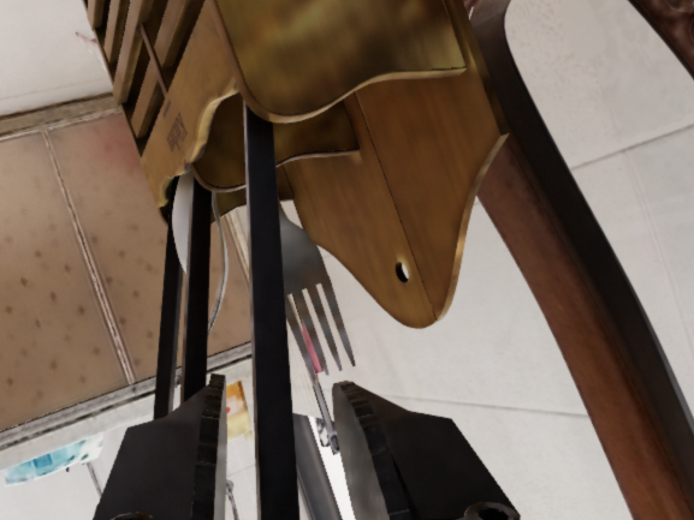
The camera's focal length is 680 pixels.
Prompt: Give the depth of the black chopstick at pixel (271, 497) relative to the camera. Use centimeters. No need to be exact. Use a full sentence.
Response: The depth of the black chopstick at pixel (271, 497) is 11 centimeters.

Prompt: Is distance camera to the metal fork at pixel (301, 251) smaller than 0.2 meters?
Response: no

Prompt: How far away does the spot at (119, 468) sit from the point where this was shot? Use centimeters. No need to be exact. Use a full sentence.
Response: Measured from the camera, the spot at (119, 468) is 8 centimeters away.

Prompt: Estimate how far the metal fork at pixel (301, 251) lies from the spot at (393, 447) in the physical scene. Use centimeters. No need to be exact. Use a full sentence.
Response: The Euclidean distance from the spot at (393, 447) to the metal fork at pixel (301, 251) measures 22 centimeters.

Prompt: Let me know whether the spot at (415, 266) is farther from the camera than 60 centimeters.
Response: no

